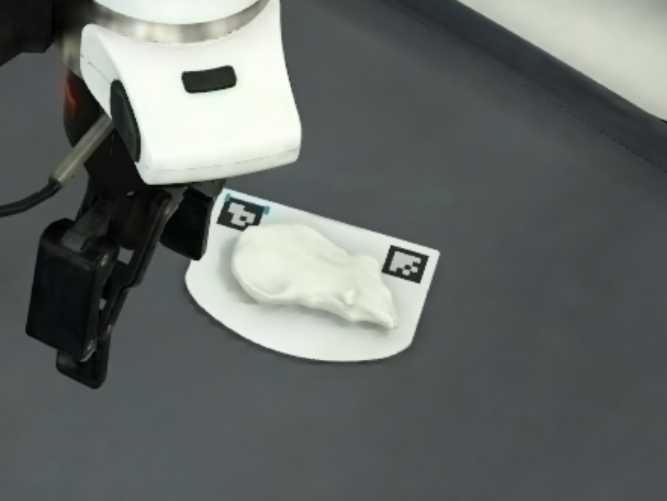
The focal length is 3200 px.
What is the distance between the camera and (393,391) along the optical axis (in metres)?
1.56

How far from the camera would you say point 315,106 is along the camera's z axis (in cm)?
167.9

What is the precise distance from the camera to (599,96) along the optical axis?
5.538ft

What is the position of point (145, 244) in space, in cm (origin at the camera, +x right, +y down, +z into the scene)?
(-7.9, -0.3, 134.0)

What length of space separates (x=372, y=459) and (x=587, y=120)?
0.26m

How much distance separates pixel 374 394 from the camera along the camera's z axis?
5.117 ft

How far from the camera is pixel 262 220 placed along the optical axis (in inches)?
63.80

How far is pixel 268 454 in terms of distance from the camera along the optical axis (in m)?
1.53

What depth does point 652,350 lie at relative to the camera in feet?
5.26

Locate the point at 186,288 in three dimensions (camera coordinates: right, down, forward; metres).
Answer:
(-0.073, 0.019, 1.587)

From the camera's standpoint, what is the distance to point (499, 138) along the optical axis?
66.25 inches

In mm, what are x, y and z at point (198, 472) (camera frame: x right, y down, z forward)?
(-64, 105, 1514)

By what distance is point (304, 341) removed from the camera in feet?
5.15

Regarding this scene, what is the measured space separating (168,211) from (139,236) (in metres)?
0.02
